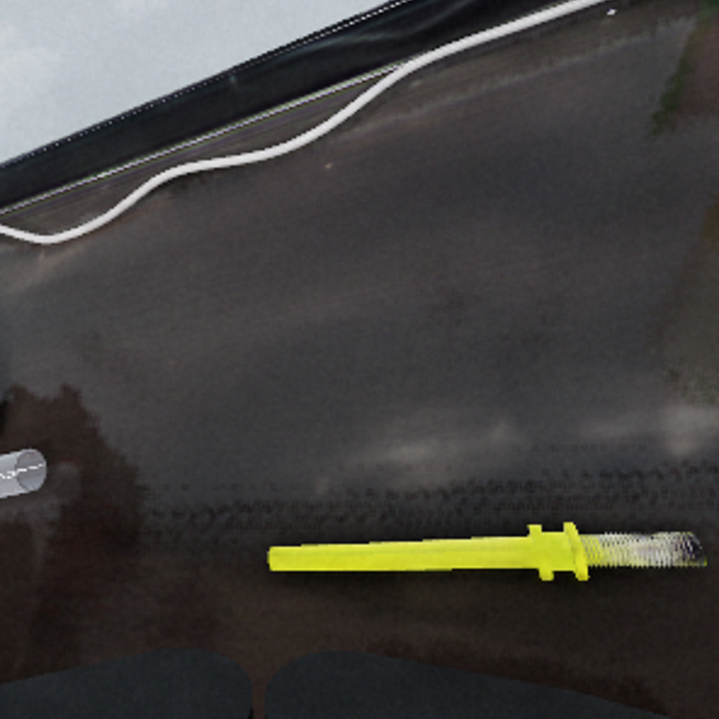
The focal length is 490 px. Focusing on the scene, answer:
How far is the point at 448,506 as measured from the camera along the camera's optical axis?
17.5 cm

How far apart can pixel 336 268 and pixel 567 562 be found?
140 mm

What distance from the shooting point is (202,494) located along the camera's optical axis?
0.193 m

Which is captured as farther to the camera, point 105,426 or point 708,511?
point 105,426

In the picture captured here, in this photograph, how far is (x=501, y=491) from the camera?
17.5 centimetres

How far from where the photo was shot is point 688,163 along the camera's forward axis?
212 mm

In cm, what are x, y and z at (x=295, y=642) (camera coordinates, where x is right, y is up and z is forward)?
(-2.7, -8.7, 16.6)

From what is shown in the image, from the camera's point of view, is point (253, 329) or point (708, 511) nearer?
point (708, 511)

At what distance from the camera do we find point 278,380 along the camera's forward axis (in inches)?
8.20

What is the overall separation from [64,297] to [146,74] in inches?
5.77

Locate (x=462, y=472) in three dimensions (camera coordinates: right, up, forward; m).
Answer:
(0.027, -0.034, 0.179)

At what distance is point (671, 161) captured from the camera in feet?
0.703

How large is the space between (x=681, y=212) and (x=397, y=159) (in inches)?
4.66

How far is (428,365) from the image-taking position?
0.198m

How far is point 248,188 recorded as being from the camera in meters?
0.267

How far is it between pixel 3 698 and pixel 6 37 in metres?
0.323
